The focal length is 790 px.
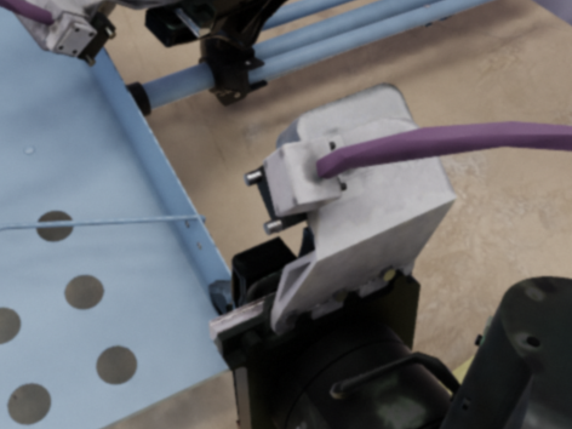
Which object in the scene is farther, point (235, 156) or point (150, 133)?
point (235, 156)

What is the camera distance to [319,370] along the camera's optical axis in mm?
279

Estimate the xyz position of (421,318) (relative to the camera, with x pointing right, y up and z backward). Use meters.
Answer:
(0.082, -0.063, -0.491)

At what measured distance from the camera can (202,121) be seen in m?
0.579

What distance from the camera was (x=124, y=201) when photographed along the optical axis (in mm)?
437

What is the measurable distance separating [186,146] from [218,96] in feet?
0.141

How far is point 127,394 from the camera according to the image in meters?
0.381

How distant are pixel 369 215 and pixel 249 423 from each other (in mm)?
101

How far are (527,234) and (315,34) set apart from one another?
203mm

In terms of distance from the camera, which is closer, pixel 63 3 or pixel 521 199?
pixel 63 3

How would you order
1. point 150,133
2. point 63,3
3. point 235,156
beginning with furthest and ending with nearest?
point 235,156 → point 150,133 → point 63,3

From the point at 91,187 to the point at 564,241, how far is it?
12.45 inches

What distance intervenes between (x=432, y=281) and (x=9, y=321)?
0.260m

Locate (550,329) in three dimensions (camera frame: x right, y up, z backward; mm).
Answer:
(67, -29, -205)

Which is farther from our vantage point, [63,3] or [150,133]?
[150,133]

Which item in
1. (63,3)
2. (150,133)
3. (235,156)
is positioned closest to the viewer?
(63,3)

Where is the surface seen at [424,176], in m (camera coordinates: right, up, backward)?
(0.044, 0.012, -0.252)

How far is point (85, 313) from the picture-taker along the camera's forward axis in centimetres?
39.9

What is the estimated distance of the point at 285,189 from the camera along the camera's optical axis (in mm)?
220

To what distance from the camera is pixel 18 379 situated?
0.377 metres

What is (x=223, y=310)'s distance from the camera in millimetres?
386

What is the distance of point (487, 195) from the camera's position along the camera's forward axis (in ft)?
1.841

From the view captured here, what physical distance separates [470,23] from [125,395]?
467 mm
